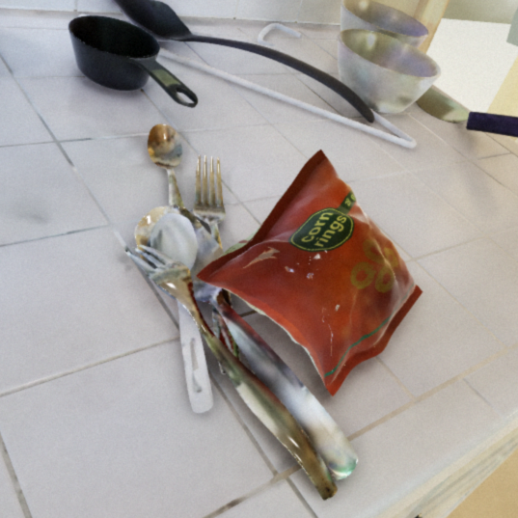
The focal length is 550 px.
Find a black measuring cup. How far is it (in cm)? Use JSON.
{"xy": [129, 66], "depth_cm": 51.7}
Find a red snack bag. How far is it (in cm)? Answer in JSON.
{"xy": [340, 314], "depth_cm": 32.4}
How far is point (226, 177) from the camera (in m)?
0.484
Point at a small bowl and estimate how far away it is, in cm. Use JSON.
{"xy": [361, 53], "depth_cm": 73.6}
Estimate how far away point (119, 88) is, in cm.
53.5
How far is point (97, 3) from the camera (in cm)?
64.9
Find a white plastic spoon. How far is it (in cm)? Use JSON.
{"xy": [188, 329], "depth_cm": 33.0}
